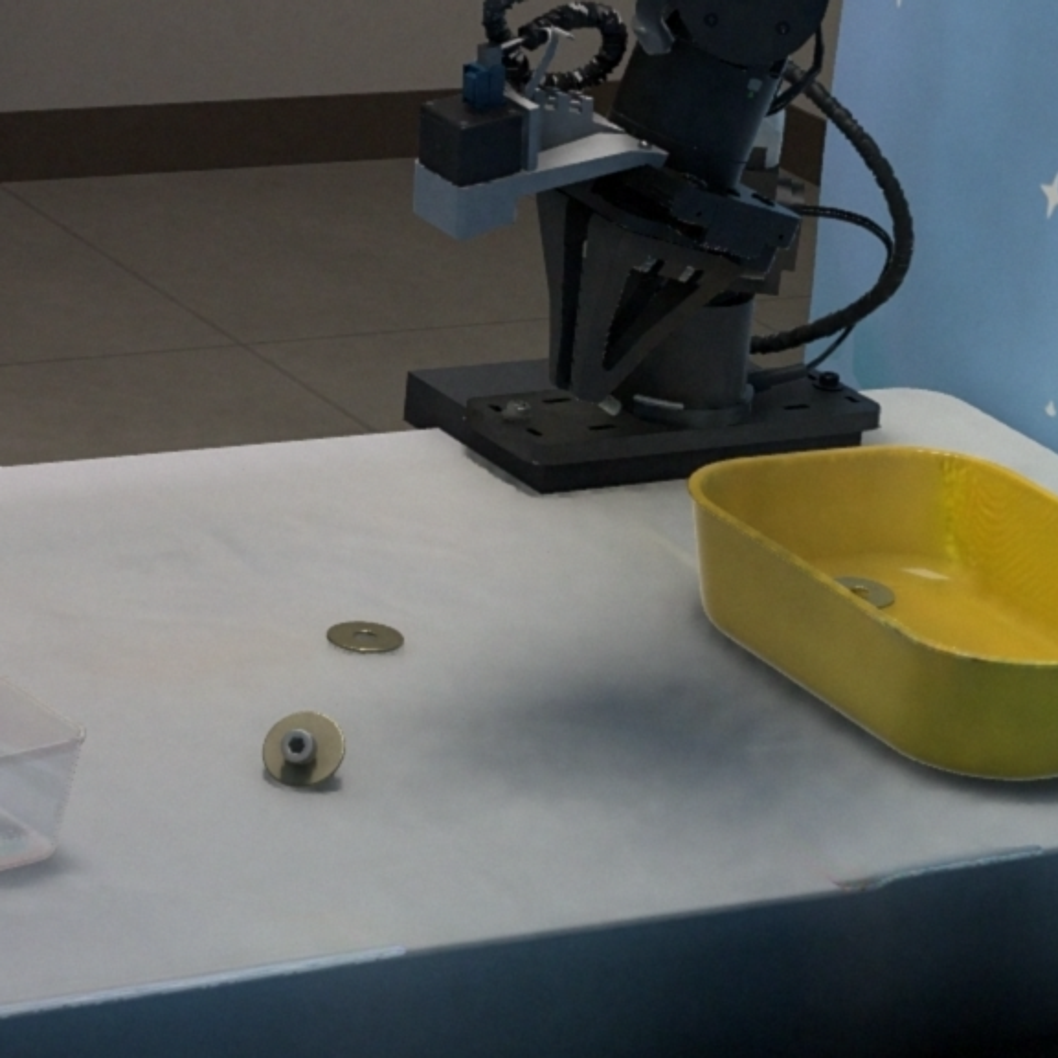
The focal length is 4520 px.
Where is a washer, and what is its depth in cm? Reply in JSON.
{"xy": [331, 750], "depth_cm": 173.5}
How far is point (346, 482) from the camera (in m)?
2.068
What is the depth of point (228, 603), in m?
1.908
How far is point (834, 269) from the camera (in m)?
2.391
